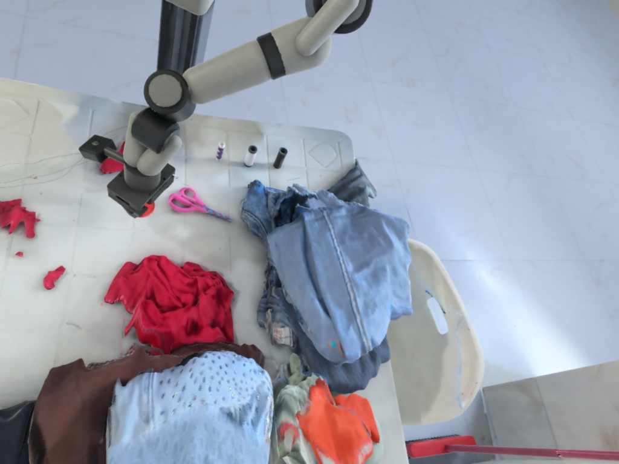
Query: Compute the depth of the light blue folded jeans at pixel <364, 269> in camera coordinates. (in meters)
Result: Approximately 0.788 meters.
Query: is the pink scissors at pixel <185, 199> further away than 0.35 meters from cam
Write 1 for yes and 0 for no.
Result: 1
Query: Which object, the crumpled red shirt at pixel <158, 299> or the point at <584, 418>, has more distance to the camera?
Result: The point at <584, 418>.
Query: How far is the light blue folded jeans at pixel <364, 269> located from the pink scissors at pixel <185, 199> (meters)?
Result: Approximately 0.392 meters.
Query: Depth-wise, the red broom at pixel <465, 441> or the orange garment at pixel <343, 434>: which comes first?
Result: The orange garment.
Query: Please determine how far apart the point at <78, 369> and the orange garment at pixel <343, 434> are. (in meters)
Result: Approximately 0.416 meters.
Query: how much further back is the point at <401, 400> compared to the point at <63, 448>
(in meters)
Result: Approximately 0.413 meters.
Query: The crumpled red shirt at pixel <158, 299> to the point at <401, 400>, how far (meters)?
Result: Approximately 0.587 meters.
